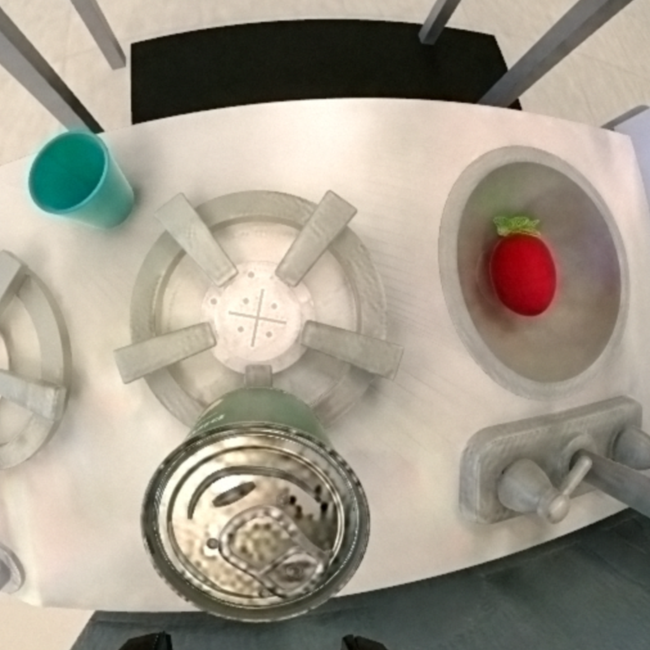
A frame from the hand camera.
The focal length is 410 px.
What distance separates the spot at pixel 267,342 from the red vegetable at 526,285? About 171mm.
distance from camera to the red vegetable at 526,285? About 248mm.
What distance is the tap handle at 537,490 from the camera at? About 184mm.
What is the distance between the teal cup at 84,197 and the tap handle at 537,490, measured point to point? About 286mm.
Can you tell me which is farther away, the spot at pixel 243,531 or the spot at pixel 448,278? The spot at pixel 448,278.
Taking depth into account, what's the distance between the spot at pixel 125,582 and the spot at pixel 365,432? About 174mm.
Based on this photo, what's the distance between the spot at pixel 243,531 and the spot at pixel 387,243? About 163mm.
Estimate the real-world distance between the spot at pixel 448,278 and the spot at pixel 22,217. About 247mm.
